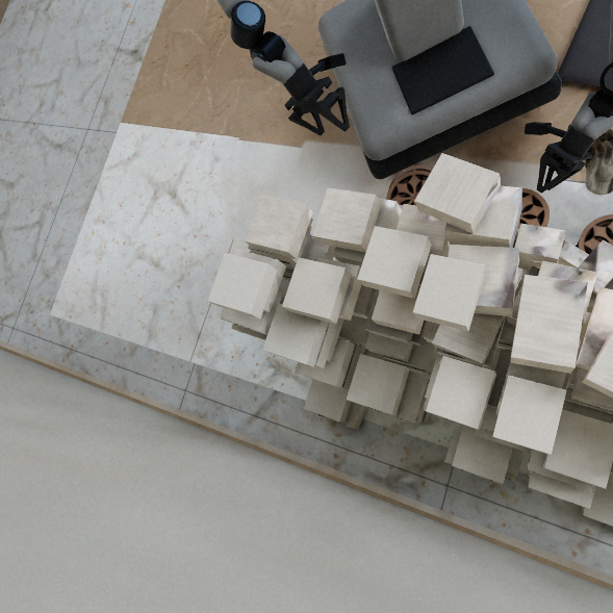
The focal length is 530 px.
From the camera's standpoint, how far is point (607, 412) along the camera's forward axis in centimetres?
94.4

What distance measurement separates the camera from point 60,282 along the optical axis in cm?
182.8

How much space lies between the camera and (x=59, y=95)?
206.3 cm

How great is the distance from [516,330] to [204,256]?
1.06m

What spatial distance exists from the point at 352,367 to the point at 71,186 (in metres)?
1.34

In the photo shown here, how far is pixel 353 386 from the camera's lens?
109.2 cm

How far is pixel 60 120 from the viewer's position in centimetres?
202.6

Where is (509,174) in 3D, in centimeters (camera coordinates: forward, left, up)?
(134.1, -51.1, 33.3)

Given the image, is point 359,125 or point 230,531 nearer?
point 230,531

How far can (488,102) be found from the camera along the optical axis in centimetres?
123.6

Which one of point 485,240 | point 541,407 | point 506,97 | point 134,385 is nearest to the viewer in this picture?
point 541,407

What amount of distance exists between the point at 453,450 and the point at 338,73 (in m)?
0.97

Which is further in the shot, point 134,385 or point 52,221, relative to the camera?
point 52,221

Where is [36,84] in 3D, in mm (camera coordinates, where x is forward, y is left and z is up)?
(2131, 1080, 887)

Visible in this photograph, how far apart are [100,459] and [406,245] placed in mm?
594

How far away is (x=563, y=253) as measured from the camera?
0.99 meters

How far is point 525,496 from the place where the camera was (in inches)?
45.65
